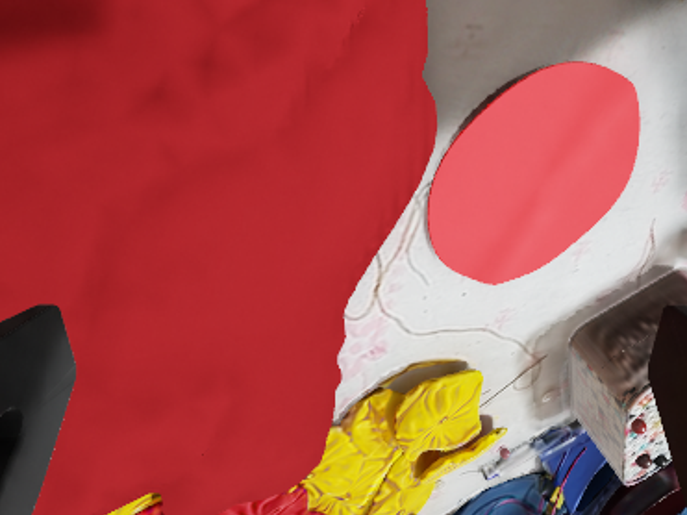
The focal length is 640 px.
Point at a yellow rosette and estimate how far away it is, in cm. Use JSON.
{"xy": [474, 452], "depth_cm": 31.0}
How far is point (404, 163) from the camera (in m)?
0.205
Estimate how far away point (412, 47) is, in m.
0.189
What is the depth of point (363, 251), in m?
0.219
